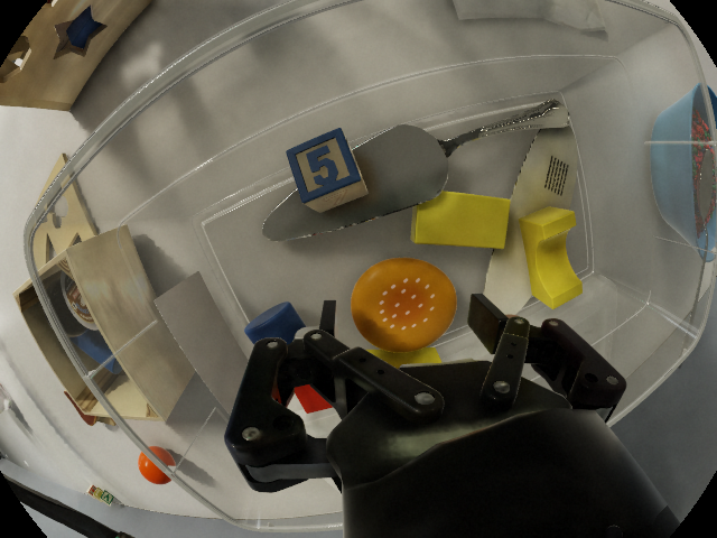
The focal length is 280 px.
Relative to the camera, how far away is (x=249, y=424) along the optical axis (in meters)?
0.07

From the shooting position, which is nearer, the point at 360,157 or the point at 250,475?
the point at 250,475

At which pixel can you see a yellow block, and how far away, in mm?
[555,286], 159 mm

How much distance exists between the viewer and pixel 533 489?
0.03 meters

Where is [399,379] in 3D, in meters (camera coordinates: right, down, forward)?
(0.013, 0.034, 0.083)

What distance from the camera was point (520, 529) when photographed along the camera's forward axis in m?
0.02

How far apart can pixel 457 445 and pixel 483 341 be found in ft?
0.39

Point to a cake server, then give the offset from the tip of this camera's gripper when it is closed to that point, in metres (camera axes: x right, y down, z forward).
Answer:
(410, 161), offset (0.001, -0.082, -0.027)

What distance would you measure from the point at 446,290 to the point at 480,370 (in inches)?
3.19

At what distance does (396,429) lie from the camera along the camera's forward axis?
7.0 centimetres

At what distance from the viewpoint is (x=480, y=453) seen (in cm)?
3.7

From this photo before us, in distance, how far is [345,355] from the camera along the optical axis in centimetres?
9.6

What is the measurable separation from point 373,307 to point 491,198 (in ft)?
0.32

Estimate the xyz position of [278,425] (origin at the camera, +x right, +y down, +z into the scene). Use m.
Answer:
(-0.024, 0.046, 0.072)

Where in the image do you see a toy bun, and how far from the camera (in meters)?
[387, 316], 0.171 meters

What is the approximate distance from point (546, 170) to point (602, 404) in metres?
0.15

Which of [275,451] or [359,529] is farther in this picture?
[275,451]

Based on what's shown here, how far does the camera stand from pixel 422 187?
0.15 meters

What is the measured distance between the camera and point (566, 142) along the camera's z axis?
150 mm

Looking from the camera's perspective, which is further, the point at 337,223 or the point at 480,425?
the point at 337,223
